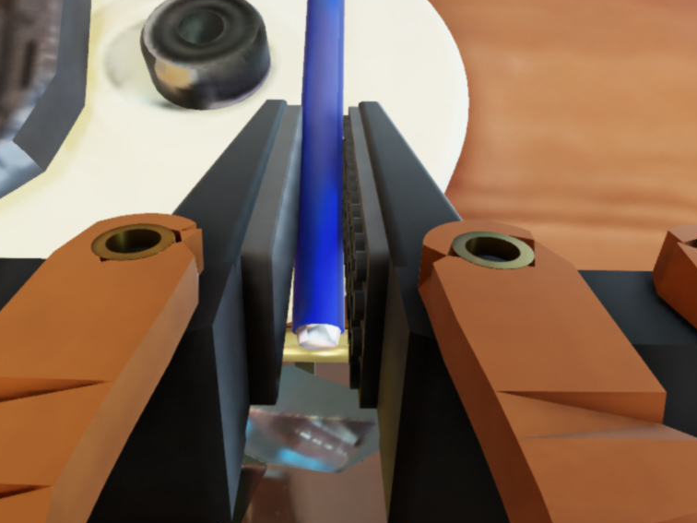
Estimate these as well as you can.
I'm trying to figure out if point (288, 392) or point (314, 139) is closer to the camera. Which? point (314, 139)
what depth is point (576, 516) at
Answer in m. 0.021 metres
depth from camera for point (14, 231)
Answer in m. 0.122 metres
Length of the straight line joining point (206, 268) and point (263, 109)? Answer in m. 0.059 metres
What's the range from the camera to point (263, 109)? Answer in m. 0.095 metres
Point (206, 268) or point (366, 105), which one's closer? point (206, 268)
